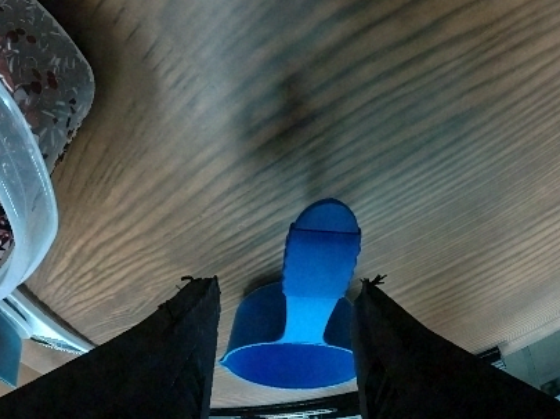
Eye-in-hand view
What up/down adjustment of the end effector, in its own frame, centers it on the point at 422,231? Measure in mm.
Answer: Move 14 mm down.
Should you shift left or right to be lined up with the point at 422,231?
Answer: For the point at 422,231, it's right.
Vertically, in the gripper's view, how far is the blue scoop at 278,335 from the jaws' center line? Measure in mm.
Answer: Just 55 mm down.
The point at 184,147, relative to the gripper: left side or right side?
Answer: Left!
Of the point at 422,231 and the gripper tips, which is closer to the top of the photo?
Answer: The point at 422,231 is nearer the top of the photo than the gripper tips.
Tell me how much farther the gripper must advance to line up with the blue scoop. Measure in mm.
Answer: Approximately 30 mm.
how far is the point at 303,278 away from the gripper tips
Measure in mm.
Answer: That's about 14 mm.
